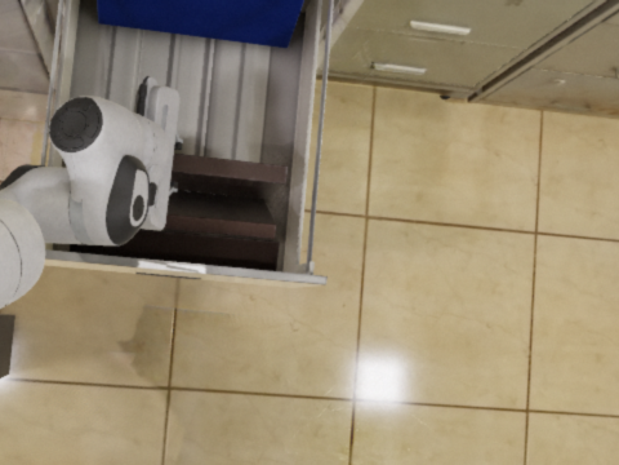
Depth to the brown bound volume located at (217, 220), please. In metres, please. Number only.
1.37
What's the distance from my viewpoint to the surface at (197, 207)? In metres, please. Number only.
1.44
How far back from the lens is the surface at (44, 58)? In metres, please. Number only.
1.66
